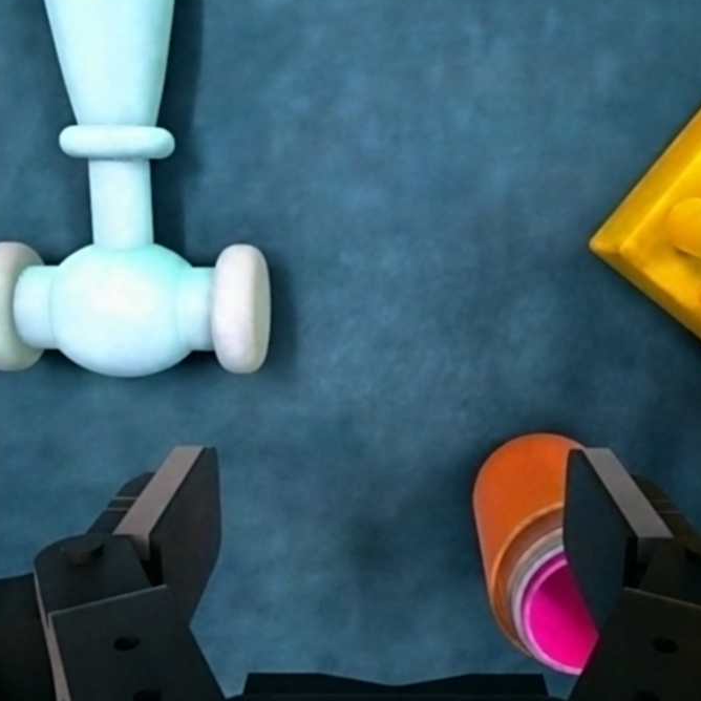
Looking down the gripper's axis, the fingertips are behind the white cup at column 548, row 549 by 3 cm.
The light blue toy hammer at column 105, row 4 lies roughly 13 cm from the fingertips.
Relative to where the jaws point in the wrist view, the white cup at column 548, row 549 is 3 cm down.
Measured at the fingertips, my distance to the spot at column 136, row 32 is 13 cm.
